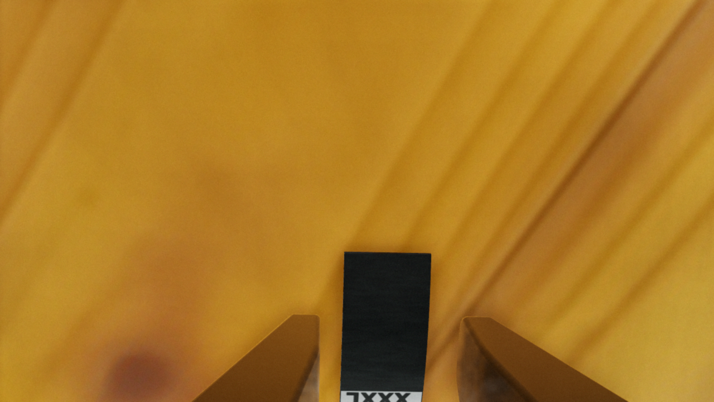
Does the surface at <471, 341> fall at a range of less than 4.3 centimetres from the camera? no
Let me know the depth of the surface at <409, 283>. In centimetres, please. 11.3 centimetres or so.
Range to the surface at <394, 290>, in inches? About 4.4 inches.
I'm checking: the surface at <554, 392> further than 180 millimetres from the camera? no
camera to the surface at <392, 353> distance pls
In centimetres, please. It's 11.5 centimetres away.
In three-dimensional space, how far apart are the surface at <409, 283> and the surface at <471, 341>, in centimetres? Just about 1.4 centimetres.
